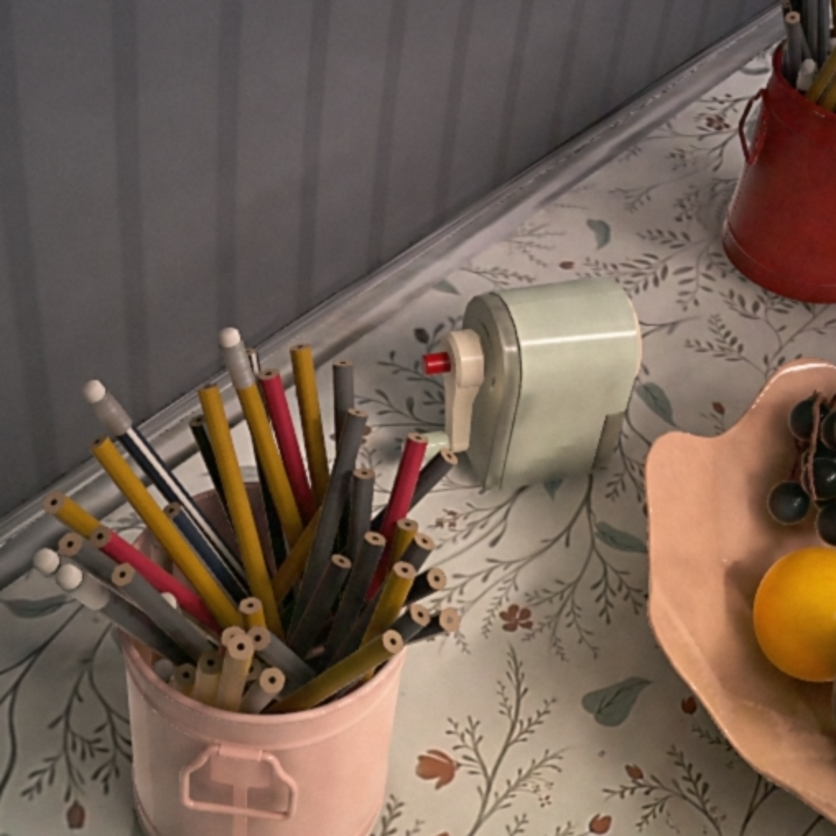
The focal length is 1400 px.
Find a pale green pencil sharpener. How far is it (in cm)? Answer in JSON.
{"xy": [550, 400], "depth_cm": 61.2}
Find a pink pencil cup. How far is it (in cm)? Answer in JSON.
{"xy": [270, 810], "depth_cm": 45.4}
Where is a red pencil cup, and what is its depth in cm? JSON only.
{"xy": [813, 171], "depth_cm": 71.8}
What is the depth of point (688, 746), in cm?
56.1
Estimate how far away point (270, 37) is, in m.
0.609
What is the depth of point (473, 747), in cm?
54.9
